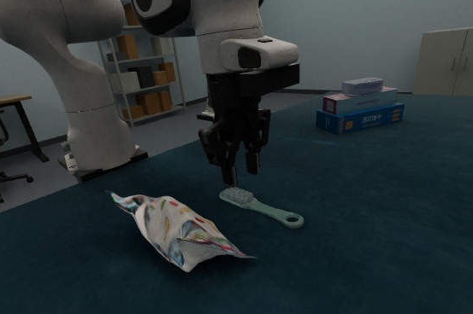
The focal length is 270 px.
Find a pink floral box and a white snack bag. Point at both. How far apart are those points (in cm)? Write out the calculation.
Pink floral box: pixel (349, 102), depth ≈ 69.7 cm
White snack bag: pixel (172, 230), depth ≈ 32.1 cm
Offset in the image plane ≈ 46.3 cm
Depth offset = 69.7 - 32.1 = 37.6 cm
Total distance = √(offset in the image plane² + depth offset²) = √(46.3² + 37.6²) = 59.6 cm
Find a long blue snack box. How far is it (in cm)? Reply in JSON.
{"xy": [348, 121], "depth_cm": 69.3}
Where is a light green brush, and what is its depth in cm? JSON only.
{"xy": [238, 198], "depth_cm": 44.3}
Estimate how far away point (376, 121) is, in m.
0.72
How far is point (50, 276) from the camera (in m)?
0.35
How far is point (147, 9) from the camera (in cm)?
33.9
